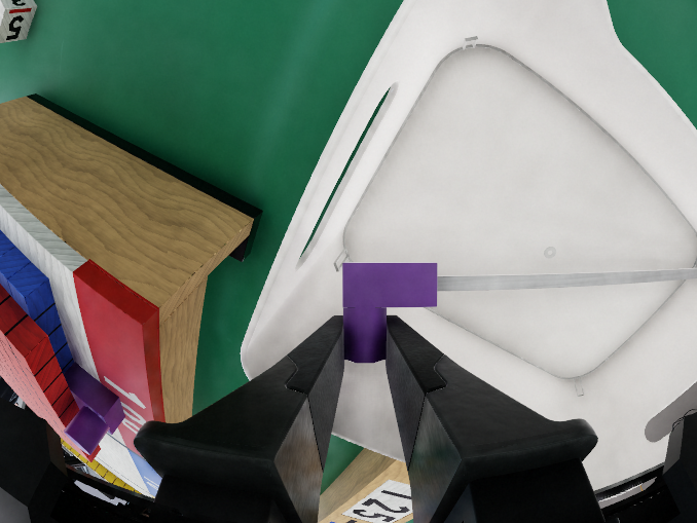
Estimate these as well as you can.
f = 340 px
Q1. Judging from the image, how far is the purple block at pixel 364,328 from the number bar at pixel 400,505? Use cm. Digits only.
A1. 20.0

Q2. Judging from the image, how far is pixel 105,191 from pixel 217,372? Use cm. Digits only.
A2. 17.4

Q3. Judging from the image, how far is pixel 126,38 from pixel 15,135? Use cm. Digits only.
A3. 8.5

Q4. Judging from the image, how far is pixel 43,174 from pixel 122,401? Use cm. Digits only.
A4. 11.4

Q5. Of the number bar at pixel 400,505 and pixel 15,135, which sits deeper in the scene?
A5. number bar at pixel 400,505

Q6. Looking at this photo, what's the depth of the purple block at pixel 364,328? Use cm. Digits only.
A6. 10.5

Q7. From this vantage point, how far off is pixel 126,38? Use cm. Digits only.
A7. 13.1

Q8. Let me know the depth of pixel 43,174. Use cm. Digits only.
A8. 11.1

